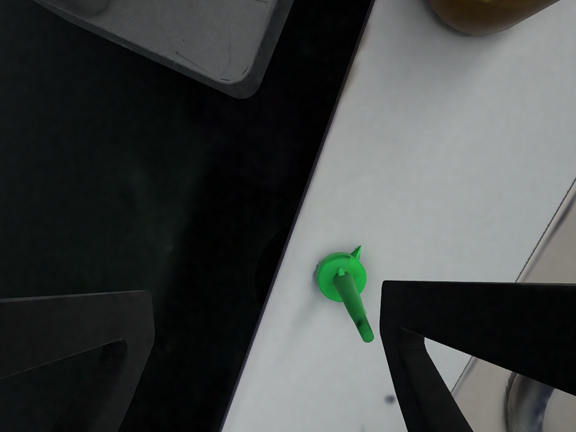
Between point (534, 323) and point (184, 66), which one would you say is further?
point (184, 66)

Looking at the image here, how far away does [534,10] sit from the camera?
139 millimetres

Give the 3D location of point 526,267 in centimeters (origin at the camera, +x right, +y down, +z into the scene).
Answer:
(13.5, 2.9, 19.4)

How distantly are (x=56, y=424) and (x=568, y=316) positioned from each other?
0.08 m

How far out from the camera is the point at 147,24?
63.6cm

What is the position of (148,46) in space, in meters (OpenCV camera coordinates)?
(-0.256, -0.310, 0.642)

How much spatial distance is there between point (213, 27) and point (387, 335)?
2.251ft

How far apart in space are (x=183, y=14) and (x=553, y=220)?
0.67 m

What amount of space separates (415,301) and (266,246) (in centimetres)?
89.5

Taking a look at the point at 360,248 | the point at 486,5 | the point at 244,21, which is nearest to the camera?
the point at 486,5

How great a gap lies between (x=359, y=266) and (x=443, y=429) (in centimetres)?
12.7

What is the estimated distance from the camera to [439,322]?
2.17 inches

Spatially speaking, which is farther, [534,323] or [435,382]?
[435,382]

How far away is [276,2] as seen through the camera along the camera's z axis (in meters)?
0.63

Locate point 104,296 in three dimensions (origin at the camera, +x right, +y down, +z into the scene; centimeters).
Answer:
(-3.6, 1.6, 6.7)

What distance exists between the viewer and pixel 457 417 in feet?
0.20

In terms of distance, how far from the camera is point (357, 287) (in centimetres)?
18.8

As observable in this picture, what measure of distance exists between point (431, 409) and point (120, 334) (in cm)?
6.4

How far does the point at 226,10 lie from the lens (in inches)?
24.84

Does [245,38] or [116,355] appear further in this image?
[245,38]

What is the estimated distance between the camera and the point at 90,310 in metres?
0.06

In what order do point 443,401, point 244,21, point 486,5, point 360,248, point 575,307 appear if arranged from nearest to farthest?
point 575,307 → point 443,401 → point 486,5 → point 360,248 → point 244,21

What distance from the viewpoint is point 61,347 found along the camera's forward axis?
56 millimetres
